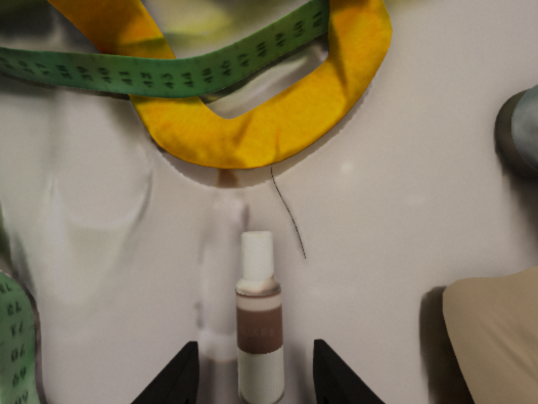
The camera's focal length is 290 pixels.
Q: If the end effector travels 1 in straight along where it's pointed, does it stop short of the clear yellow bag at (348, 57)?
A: yes
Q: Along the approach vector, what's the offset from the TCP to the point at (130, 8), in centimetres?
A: 6.9 cm
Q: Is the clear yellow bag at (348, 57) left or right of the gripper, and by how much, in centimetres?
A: right: 4.6 cm
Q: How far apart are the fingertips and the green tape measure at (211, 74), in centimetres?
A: 11.6 cm
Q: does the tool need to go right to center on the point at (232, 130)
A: no
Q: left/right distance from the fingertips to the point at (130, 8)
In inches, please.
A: left: 2.3 in
